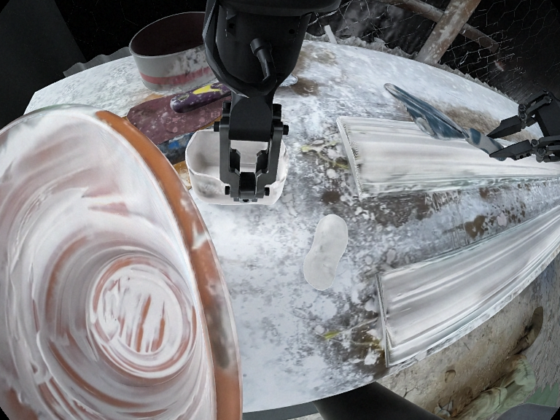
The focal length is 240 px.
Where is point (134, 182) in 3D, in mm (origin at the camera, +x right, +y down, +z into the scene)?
(-91, -17, 128)

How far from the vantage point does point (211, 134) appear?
238 millimetres

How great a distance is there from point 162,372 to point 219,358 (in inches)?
8.60

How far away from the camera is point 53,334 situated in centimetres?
15.2

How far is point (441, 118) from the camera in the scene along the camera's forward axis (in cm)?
17.5

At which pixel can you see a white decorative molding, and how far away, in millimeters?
(445, 301), 241 millimeters

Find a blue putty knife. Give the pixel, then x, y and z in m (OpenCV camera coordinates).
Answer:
(445,128), at (0.154, -0.076, 0.173)

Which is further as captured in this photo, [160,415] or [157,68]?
[157,68]

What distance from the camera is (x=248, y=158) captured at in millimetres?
282

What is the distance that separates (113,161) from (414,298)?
32.8cm

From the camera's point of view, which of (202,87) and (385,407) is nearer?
(385,407)

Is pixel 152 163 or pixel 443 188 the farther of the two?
pixel 443 188

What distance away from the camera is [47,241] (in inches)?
6.40

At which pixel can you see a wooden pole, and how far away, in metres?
(444, 30), 0.382 metres

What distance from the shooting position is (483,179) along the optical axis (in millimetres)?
346

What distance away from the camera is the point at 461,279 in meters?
0.258

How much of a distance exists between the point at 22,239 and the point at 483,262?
608 millimetres

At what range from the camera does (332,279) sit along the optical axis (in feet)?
0.837

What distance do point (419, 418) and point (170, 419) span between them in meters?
0.275

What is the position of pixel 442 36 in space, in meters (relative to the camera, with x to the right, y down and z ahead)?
(0.435, -0.464, 0.399)

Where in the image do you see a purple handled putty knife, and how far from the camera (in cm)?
(183, 100), 29.8 cm
